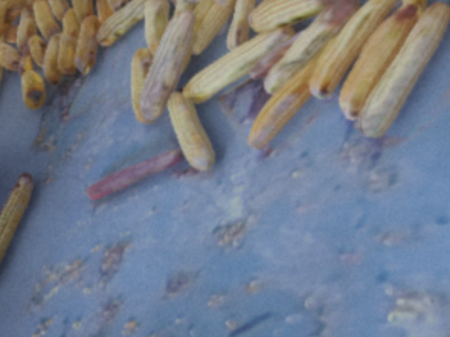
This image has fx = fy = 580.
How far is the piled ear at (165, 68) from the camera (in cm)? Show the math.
Real size ≈ 20.1 cm
Endpoints: (146, 118), (189, 10)
Size in the image = √((189 − 146)² + (118 − 10)²) = 116 px
Distance from the camera = focal length × real size ÷ size in the image = 580 × 20.1 ÷ 116 = 100.5 cm
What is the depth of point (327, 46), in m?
0.823
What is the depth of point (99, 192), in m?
0.987
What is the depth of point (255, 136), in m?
0.816
